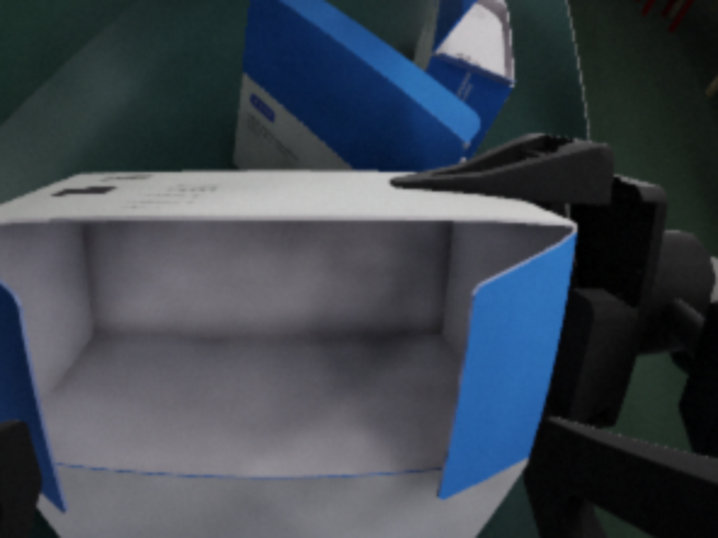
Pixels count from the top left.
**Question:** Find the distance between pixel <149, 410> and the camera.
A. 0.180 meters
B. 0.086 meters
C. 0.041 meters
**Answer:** A.

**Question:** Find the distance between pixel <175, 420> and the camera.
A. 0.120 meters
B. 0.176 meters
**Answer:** B.

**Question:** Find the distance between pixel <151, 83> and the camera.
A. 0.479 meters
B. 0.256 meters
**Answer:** A.

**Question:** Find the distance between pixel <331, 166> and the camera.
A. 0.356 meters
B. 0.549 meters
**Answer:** A.

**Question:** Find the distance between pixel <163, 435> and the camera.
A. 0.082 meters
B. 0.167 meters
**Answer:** B.

